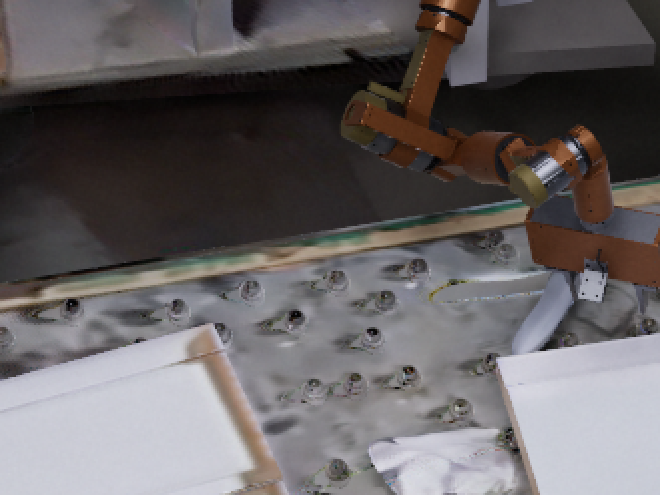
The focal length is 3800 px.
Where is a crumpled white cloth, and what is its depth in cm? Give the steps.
Position in the image: (411, 470)
Edges: (377, 469), (516, 461)
Apparent size = √((516 − 377)² + (469 − 461)²) = 139 px
Real size ≈ 15.9 cm
Depth = focal length × real size / apparent size = 3800 × 15.9 / 139 = 434.7 cm
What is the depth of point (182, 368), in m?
4.331
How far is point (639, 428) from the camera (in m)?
4.261
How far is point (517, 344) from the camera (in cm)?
439.7
